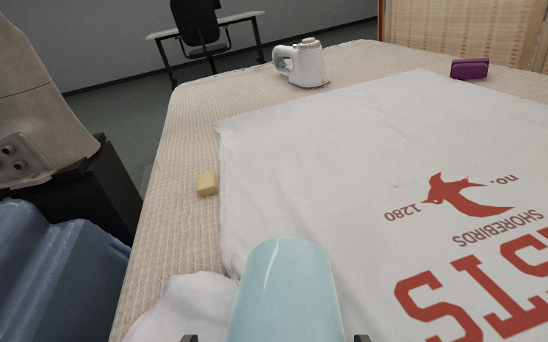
<question>Which is more close to camera, the white iron @ (306, 58) or the purple toy block @ (475, 65)? Format: JSON</question>
<answer>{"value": "purple toy block"}</answer>
<question>What is the true 3D distance from pixel (363, 102) to the yellow block @ (207, 178) (m)? Format: JSON</question>
<answer>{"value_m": 0.331}</answer>
<question>Estimate depth: the yellow block @ (207, 178). I need it in m. Format: JSON</question>
<answer>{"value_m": 0.401}</answer>
<question>what is distance of pixel (184, 250) to the camera
I need it in m. Format: JSON</question>
<answer>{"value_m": 0.312}</answer>
<question>Say the depth of pixel (363, 102). I need it in m. Format: JSON</question>
<answer>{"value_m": 0.541}</answer>
<question>Depth to pixel (66, 111), please. I need it in m. Format: JSON</question>
<answer>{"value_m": 0.535}</answer>
<question>Estimate the camera's range to pixel (356, 308). I need it in m. Format: JSON</question>
<answer>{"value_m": 0.218}</answer>
<question>Identify the one closer to the camera: pixel (258, 318) or pixel (12, 29). Format: JSON</question>
<answer>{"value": "pixel (258, 318)"}</answer>
